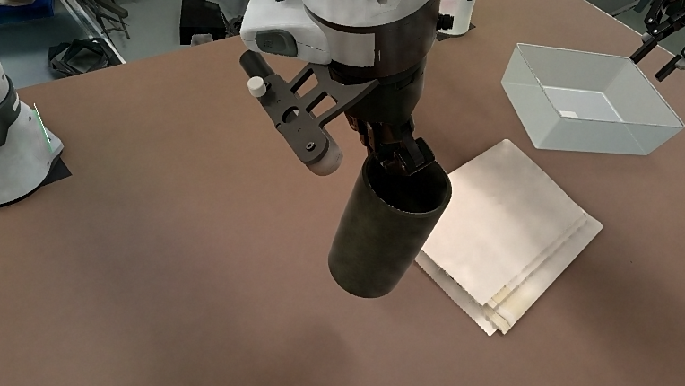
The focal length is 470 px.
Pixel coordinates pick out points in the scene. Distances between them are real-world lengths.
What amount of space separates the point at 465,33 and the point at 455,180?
585 mm

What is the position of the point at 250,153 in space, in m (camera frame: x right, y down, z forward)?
(-0.157, -0.067, 0.813)

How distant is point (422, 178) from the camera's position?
0.498 metres

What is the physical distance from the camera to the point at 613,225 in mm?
905

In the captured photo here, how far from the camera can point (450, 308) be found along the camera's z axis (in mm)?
706

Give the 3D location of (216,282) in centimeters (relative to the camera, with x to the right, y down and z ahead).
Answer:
(-17.2, 12.2, 64.8)

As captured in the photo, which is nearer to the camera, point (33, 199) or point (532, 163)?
point (33, 199)

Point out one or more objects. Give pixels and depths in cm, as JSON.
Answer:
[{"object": "dark vase", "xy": [375, 228], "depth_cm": 45.3}, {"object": "cream folded cloth", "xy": [514, 262], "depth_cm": 76.0}, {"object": "pale grey open box", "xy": [579, 85], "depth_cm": 118.1}]

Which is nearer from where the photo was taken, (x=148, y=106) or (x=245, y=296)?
(x=245, y=296)

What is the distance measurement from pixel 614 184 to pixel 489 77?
0.371 m

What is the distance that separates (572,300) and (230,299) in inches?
21.20

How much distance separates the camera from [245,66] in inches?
14.18

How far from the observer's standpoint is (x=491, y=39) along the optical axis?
1.272 meters

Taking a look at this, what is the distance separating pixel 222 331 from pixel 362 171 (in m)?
0.306

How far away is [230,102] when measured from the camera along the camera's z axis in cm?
88.4

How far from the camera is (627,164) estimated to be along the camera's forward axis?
3.424 feet

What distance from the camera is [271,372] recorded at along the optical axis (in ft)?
1.930

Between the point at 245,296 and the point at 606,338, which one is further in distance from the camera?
the point at 606,338
